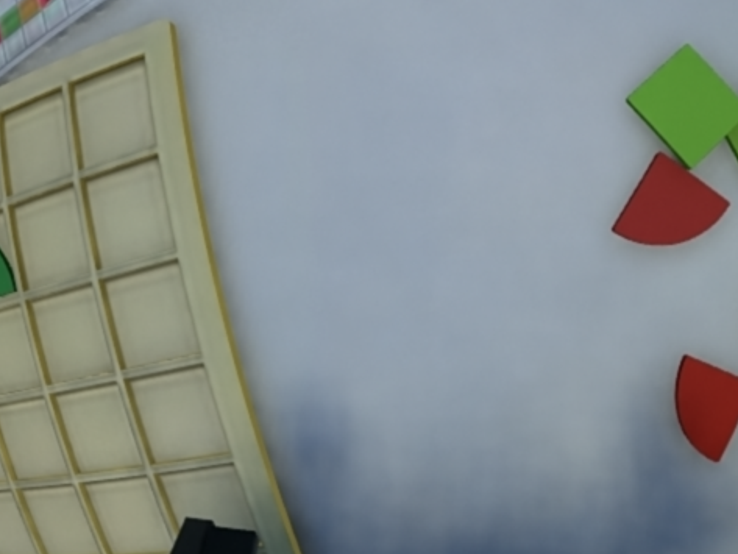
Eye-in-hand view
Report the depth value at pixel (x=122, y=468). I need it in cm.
Depth: 16.9 cm.
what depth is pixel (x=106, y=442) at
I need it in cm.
Its depth is about 17.0 cm.
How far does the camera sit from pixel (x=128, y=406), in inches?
Maybe 6.5 in.
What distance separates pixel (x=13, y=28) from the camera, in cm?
Its depth is about 16.5 cm.
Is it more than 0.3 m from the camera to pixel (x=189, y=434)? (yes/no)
no
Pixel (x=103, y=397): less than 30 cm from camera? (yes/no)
yes
